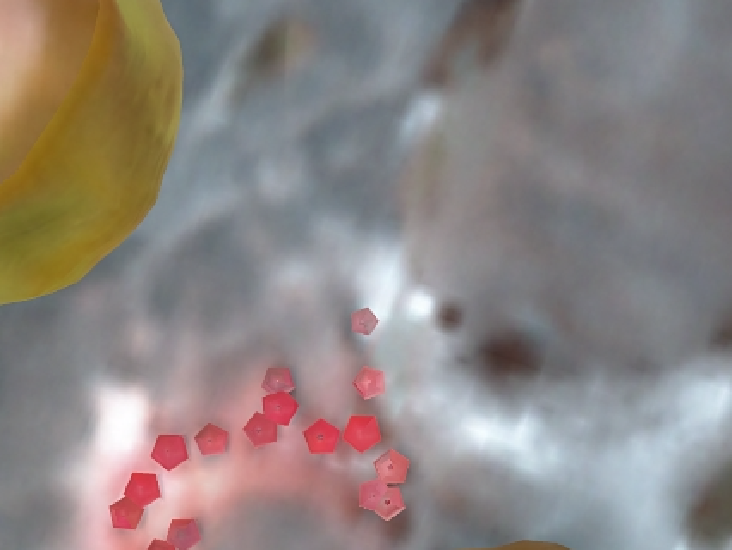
The z-distance from the camera to the surface at (330,425) is 12.1 centimeters.
The surface at (138,7) has a depth from the camera of 10.4 centimeters.
Along the camera's viewing axis, the surface at (141,145) is 11.1 centimeters out.
The surface at (102,55) and the surface at (131,43) sit about 0.5 centimeters from each other.
Measured from the camera, the farther of the surface at (102,55) and the surface at (117,523) is the surface at (117,523).
In this image, the depth of the surface at (131,43) is roughly 10.0 centimeters.
Measured from the camera, the surface at (107,50) is 9.6 centimeters away.
